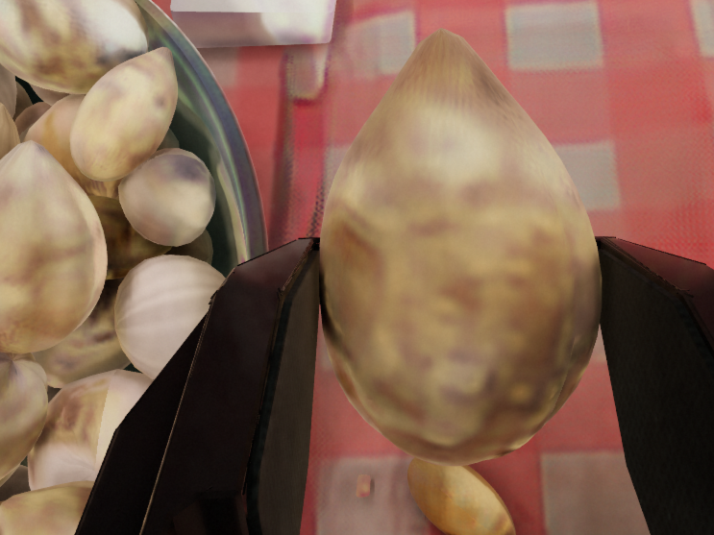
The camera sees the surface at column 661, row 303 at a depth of 7.9 cm.
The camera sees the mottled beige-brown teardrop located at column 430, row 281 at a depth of 8.7 cm.
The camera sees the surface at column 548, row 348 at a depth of 9.1 cm.
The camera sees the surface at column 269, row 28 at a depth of 29.3 cm.
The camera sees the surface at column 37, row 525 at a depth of 15.5 cm.
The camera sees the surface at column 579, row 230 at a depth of 9.5 cm.
